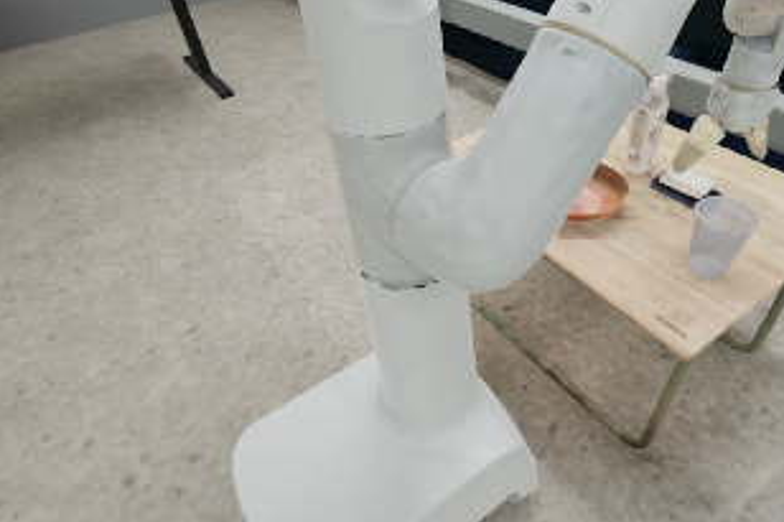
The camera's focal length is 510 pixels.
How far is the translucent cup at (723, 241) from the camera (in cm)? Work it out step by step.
Actual size ~ 14.2 cm
Opposite edges: (718, 277), (730, 198)
Apparent size = sqrt((730 - 718)**2 + (277 - 198)**2) = 80 px
Distance from the camera = focal length * actual size / apparent size = 510 * 14.2 / 80 = 90.5 cm
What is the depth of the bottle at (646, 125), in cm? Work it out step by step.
Actual size ~ 19.1 cm
Opposite edges: (635, 172), (656, 86)
Apparent size = sqrt((656 - 635)**2 + (172 - 86)**2) = 89 px
Distance from the camera = focal length * actual size / apparent size = 510 * 19.1 / 89 = 109.4 cm
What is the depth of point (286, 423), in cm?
96.2
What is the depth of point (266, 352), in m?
1.44
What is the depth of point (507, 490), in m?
0.98
